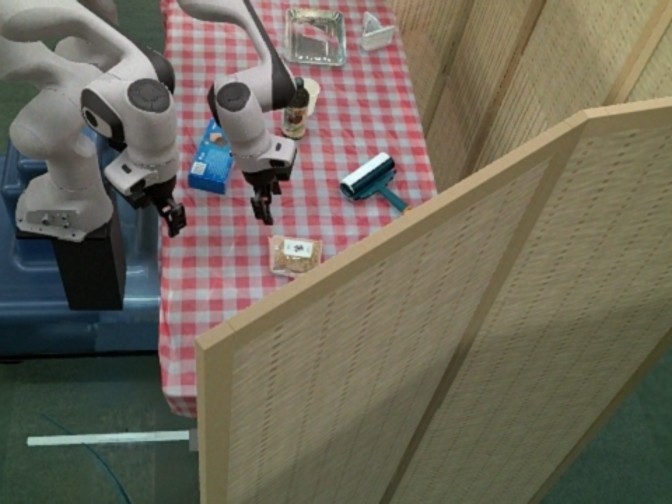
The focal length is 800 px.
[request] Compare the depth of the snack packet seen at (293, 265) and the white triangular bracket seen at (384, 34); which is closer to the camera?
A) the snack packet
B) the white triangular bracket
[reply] A)
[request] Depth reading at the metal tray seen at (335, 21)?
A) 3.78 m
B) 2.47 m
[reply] B)
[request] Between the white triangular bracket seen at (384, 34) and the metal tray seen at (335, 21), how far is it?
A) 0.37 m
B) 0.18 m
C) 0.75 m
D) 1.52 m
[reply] B)
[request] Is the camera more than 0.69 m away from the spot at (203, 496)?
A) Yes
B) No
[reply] A)
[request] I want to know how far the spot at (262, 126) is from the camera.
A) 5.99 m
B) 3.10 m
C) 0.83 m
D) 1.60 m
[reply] D)
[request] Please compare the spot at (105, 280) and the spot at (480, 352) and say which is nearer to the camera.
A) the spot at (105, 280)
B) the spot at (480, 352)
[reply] B)
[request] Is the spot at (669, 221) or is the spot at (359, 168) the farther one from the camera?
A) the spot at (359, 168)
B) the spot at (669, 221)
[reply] A)
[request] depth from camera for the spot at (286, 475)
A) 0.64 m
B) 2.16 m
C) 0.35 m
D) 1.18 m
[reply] D)
